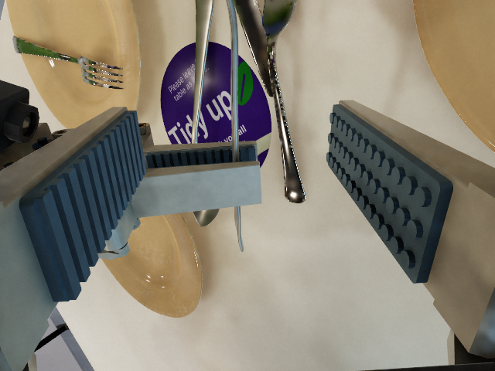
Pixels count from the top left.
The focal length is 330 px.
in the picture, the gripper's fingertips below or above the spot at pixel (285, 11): below
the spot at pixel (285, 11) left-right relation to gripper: right
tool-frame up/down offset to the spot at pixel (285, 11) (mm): 38 up
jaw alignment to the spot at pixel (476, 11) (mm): 110 right; 36 up
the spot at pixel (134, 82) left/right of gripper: left
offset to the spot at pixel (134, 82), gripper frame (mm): 87 left; 16 down; 215 forward
